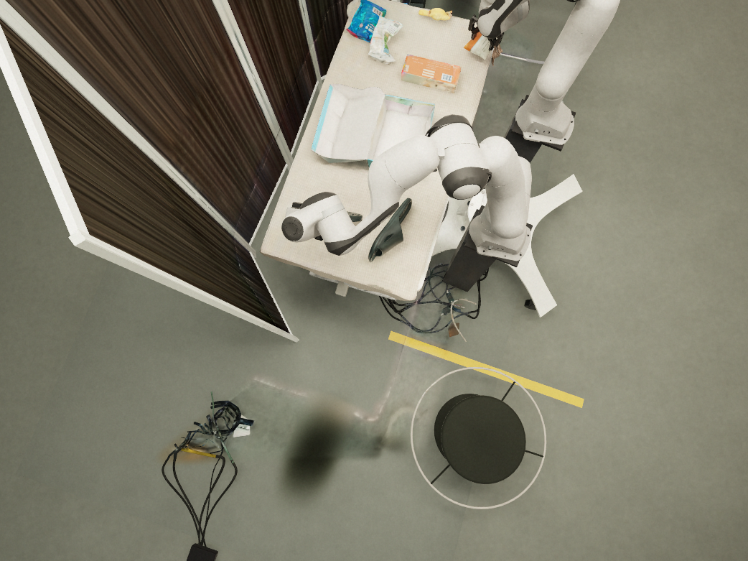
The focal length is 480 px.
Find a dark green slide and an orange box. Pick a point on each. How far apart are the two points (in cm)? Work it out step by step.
Dark green slide: pixel (394, 233), depth ≈ 167.2 cm
Orange box: pixel (425, 68), depth ≈ 186.6 cm
Gap in the image plane ≈ 67.1 cm
Depth gap = 186.6 - 167.2 = 19.4 cm
Total distance = sqrt(gap in the image plane^2 + depth gap^2) = sqrt(67.1^2 + 19.4^2) = 69.8 cm
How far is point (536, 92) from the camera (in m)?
1.661
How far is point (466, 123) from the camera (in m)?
1.175
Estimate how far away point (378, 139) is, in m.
1.859
